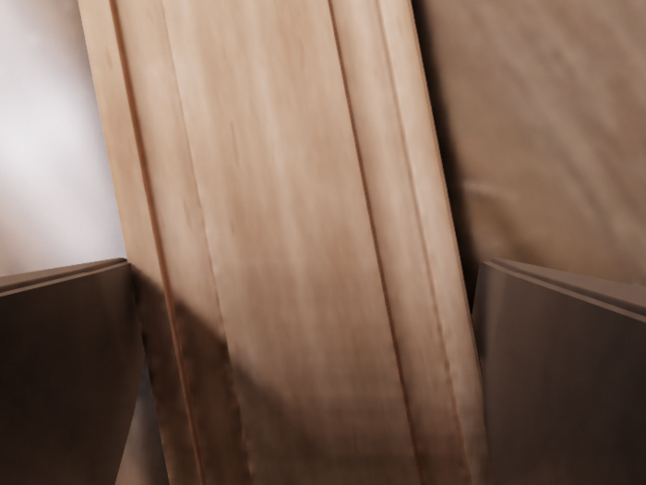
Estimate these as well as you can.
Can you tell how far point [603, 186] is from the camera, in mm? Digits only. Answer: 121
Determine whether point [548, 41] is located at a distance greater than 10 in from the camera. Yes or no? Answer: No.
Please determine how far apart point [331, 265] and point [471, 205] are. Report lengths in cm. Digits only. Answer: 2.3
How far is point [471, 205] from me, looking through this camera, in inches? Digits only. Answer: 4.8
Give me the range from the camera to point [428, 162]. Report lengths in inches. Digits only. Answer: 4.3
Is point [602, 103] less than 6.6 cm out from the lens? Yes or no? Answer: No.
